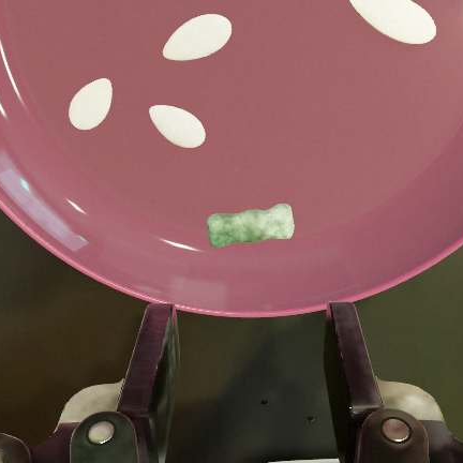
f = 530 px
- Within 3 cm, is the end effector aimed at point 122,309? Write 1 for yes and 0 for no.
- 0
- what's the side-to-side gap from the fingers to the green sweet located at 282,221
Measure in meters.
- Right: 0.011 m
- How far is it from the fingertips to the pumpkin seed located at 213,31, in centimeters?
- Approx. 8.6 cm
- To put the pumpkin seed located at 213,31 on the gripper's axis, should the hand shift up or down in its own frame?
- Up
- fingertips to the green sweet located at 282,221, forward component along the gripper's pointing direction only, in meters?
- Approx. 0.046 m
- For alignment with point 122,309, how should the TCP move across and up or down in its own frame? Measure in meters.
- Left: 0.051 m, then down: 0.037 m
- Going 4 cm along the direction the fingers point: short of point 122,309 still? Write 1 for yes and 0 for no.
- 1
